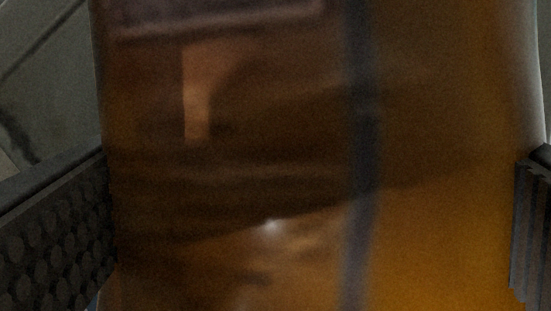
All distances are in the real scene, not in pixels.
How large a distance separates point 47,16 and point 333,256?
6.57 inches

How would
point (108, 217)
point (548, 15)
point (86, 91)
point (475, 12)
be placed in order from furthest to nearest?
point (86, 91) → point (548, 15) → point (108, 217) → point (475, 12)

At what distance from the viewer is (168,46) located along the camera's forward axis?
7.1 centimetres

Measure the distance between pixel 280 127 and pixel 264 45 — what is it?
0.039ft

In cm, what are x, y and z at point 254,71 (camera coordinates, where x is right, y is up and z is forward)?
(-0.3, 1.2, 6.6)

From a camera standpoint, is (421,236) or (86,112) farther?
(86,112)

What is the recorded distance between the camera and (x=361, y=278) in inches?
2.82

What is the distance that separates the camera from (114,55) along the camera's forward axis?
0.266 feet

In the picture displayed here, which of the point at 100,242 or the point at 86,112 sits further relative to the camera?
the point at 86,112

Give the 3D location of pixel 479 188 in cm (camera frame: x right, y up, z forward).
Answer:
(3.2, -0.5, 7.2)

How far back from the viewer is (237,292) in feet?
0.243

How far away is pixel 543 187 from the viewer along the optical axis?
0.065 m

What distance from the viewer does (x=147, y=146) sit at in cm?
7.7

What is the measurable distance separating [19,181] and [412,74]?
0.195ft

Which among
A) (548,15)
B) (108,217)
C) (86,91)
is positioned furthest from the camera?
(86,91)

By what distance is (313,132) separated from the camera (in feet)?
0.219

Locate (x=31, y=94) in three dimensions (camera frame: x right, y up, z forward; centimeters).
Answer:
(-9.7, 2.4, 19.1)

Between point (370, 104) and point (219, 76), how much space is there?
0.072ft

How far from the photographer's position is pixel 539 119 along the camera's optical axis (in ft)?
0.260

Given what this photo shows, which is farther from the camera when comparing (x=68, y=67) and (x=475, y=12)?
(x=68, y=67)

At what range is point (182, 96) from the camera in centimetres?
7.1

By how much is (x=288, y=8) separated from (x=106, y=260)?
5.4cm

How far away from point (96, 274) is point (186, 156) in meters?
0.027
